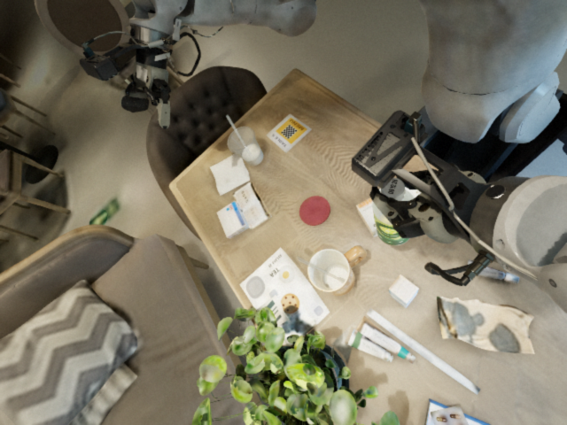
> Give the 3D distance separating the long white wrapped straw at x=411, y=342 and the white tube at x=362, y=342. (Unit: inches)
It comes to 4.0 inches.
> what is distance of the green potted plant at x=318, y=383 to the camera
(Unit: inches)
The camera is 15.6 inches from the green potted plant at x=318, y=383.
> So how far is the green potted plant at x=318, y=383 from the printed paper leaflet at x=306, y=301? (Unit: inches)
Looks like 12.5 inches.
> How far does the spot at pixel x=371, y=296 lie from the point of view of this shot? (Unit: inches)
Around 26.3 inches.
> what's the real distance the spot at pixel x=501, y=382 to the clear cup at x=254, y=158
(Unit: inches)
About 31.1 inches.
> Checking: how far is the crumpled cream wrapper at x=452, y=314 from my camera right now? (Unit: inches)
About 23.0 inches from the camera.
